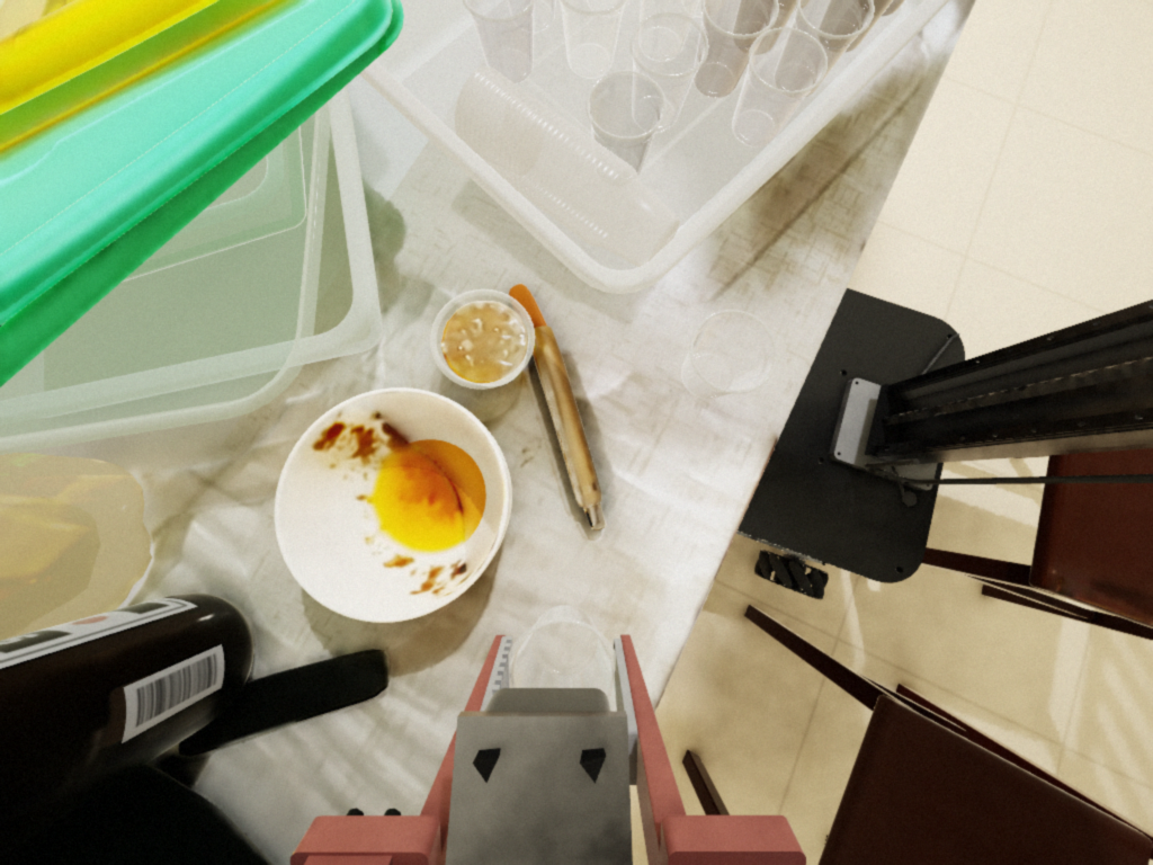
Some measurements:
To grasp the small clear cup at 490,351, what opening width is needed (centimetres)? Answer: It's about 5.7 cm across.
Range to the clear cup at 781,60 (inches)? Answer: The depth is 8.7 in.
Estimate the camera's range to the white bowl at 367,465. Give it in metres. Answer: Looks like 0.199 m.
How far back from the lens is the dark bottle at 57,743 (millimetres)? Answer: About 122 mm.
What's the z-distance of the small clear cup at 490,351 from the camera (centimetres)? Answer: Close to 20.0 cm.
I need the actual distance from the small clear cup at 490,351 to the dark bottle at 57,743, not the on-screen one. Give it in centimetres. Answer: Around 21.0 cm, point to point.
